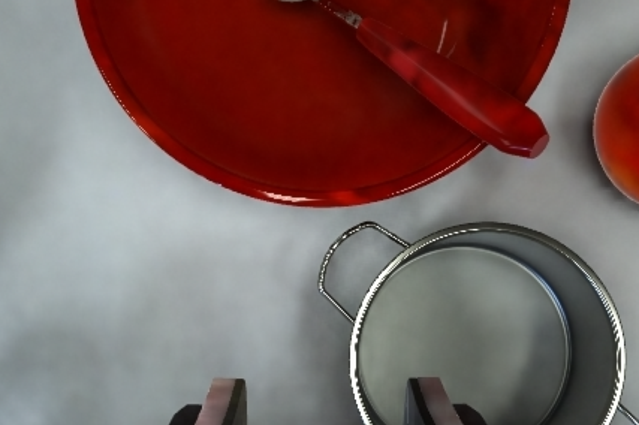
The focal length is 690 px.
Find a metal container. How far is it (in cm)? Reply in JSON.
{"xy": [457, 292], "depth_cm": 27.7}
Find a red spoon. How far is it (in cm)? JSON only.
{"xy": [389, 45], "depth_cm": 23.4}
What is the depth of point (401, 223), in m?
0.278
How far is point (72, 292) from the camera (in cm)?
27.9
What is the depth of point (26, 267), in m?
0.279
